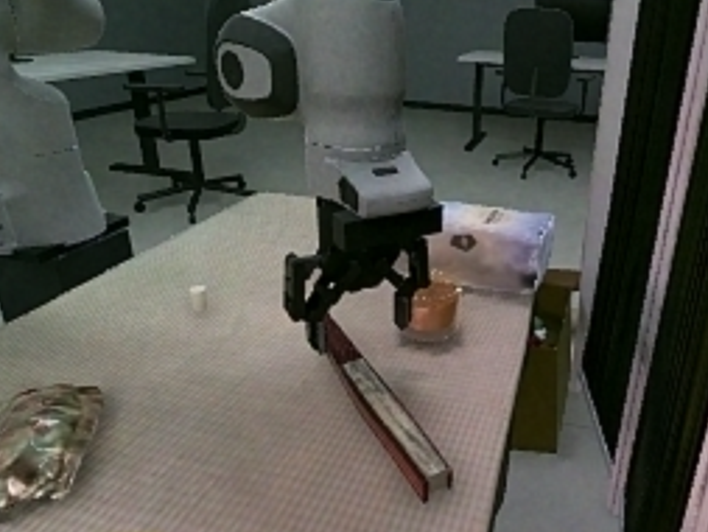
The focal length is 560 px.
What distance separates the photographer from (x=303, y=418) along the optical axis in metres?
0.588

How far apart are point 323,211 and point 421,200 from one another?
9.9 centimetres

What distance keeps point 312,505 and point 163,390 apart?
0.764ft

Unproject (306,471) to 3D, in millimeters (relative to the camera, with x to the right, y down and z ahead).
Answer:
(-29, 177, 524)

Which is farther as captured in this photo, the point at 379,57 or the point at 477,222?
the point at 477,222

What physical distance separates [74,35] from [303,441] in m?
0.716

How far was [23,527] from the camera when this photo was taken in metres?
0.509

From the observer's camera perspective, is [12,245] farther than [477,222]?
Yes

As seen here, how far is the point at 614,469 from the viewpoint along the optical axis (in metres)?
1.256

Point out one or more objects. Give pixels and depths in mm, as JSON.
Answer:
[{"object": "packet", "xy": [29, 429], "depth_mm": 569}]

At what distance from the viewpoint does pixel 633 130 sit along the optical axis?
47.18 inches

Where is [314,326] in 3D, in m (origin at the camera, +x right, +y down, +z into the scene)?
(-0.025, 0.054, 0.560)

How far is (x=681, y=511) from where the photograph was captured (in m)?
0.621

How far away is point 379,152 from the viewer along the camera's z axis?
1.538 feet

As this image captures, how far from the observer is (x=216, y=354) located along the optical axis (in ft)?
2.306

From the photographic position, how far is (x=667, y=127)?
0.975m

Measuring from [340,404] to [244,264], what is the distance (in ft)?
1.241
